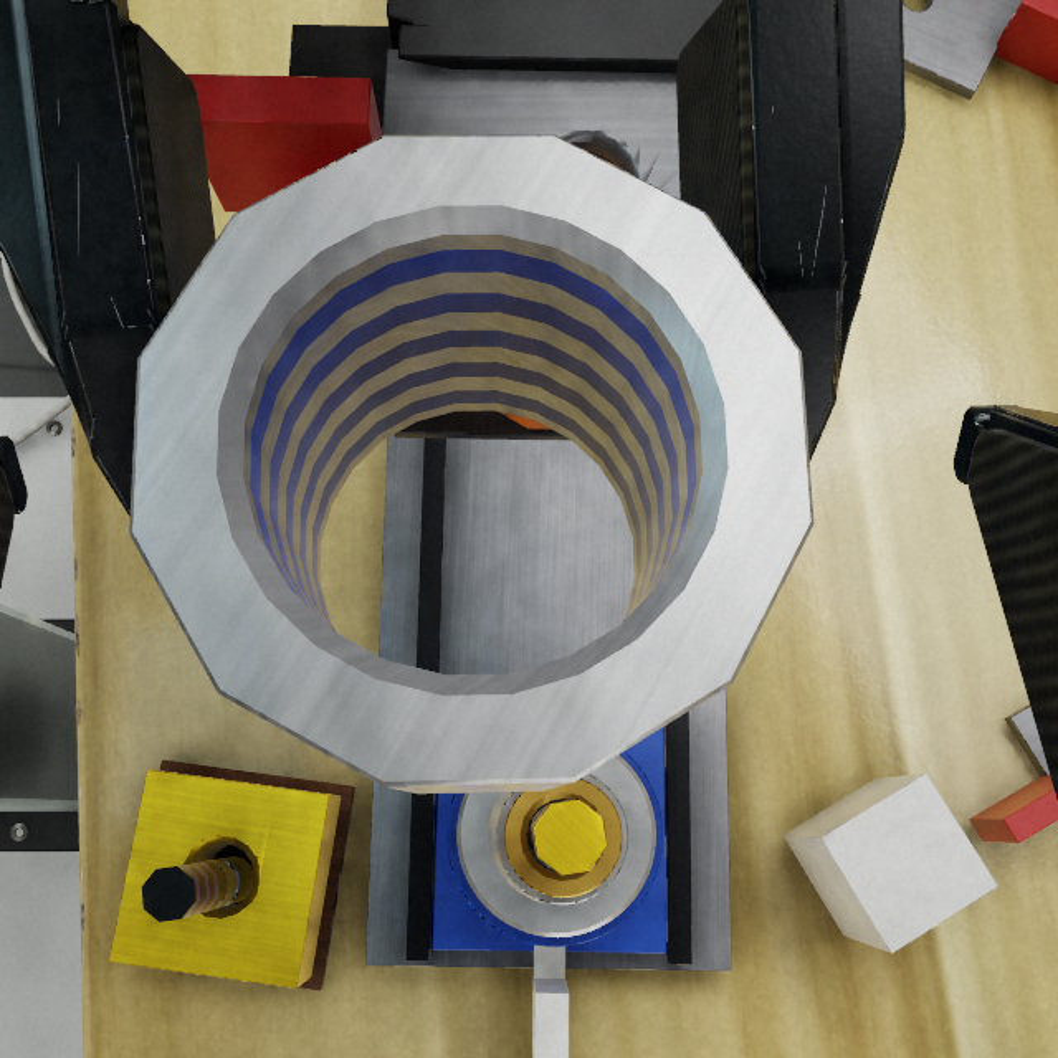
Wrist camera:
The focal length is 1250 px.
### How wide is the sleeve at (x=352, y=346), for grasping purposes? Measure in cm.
4.6 cm.

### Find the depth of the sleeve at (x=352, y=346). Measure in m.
0.102 m.

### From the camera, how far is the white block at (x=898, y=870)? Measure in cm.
30.2 cm.

